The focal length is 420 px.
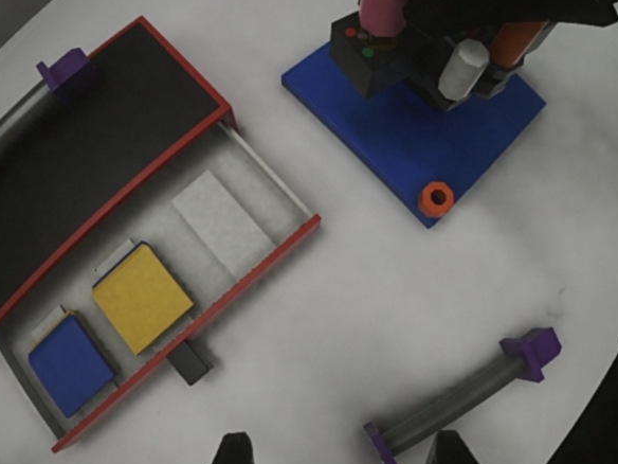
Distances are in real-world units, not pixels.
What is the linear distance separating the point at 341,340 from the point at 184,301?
0.098m

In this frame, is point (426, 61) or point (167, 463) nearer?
point (426, 61)

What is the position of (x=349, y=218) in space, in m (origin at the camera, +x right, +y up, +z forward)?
(0.026, 0.009, 0.273)

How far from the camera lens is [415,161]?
10.57 inches

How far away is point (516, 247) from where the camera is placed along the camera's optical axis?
0.889ft

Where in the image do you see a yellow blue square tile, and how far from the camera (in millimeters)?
[126, 298], 236 millimeters

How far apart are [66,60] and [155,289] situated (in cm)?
15.5

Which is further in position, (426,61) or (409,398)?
(409,398)

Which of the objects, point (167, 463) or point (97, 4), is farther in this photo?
point (97, 4)

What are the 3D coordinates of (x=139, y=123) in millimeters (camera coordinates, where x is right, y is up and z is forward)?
(-104, 66, 238)

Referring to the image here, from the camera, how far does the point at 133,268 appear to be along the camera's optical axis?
0.240 meters

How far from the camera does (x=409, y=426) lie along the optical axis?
226 mm

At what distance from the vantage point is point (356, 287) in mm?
263

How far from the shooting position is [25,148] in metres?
0.234

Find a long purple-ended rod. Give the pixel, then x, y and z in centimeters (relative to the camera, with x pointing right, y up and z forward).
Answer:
(526, 348), at (13.2, -7.1, 22.6)

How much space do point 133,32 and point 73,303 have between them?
0.189 m

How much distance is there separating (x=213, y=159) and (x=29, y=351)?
7.36 inches

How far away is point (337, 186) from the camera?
10.90 inches

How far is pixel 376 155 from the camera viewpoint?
269 millimetres
